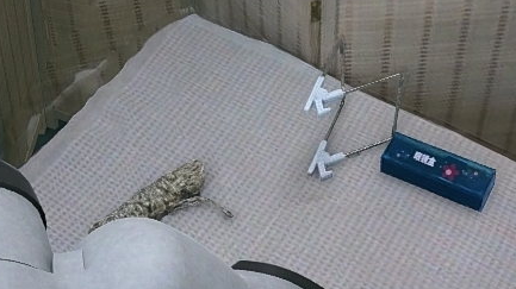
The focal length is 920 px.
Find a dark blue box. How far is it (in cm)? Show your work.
Position in the image: (449, 181)
Edge pixels: (384, 151), (490, 191)
Apparent size = √((490 - 384)² + (191 - 151)²) = 113 px
Real size ≈ 17.1 cm
Depth = focal length · real size / apparent size = 920 · 17.1 / 113 = 139.2 cm
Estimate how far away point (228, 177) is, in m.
1.425
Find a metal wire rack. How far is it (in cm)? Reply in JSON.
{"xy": [317, 96], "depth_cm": 132.1}
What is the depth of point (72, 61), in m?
2.286
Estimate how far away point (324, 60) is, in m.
1.621
